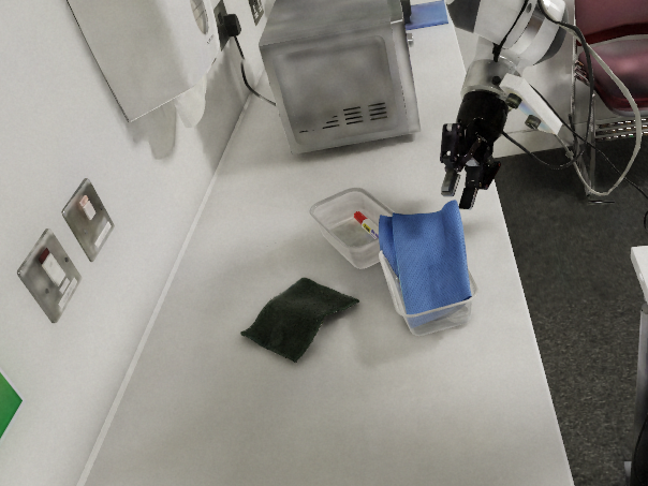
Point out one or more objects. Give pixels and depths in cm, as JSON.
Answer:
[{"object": "silver microwave oven", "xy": [367, 75], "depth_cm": 127.0}, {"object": "clear plastic container", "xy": [455, 314], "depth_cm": 85.0}, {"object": "blue cloth", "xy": [422, 266], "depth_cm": 93.9}]

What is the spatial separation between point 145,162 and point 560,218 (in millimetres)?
1850

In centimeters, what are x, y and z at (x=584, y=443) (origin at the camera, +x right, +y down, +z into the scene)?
(70.2, 54.3, 166.1)

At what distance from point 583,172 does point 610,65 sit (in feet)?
1.54

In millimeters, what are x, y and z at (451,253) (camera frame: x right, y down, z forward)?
(185, 16, 917)

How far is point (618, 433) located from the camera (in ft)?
5.43

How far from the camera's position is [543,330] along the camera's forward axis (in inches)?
79.83

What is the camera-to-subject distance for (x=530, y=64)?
3.175 ft

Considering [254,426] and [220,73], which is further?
[220,73]

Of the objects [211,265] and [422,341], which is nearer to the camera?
[422,341]

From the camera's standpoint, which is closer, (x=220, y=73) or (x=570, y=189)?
(x=220, y=73)

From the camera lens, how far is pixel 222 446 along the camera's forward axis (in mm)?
807

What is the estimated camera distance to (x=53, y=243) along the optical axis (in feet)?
2.74

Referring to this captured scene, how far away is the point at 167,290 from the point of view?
1.11 meters

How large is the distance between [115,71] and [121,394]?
480mm

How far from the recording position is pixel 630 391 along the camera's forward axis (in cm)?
175.4

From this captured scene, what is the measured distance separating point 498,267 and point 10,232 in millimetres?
639

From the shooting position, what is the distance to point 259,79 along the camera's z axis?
73.61 inches
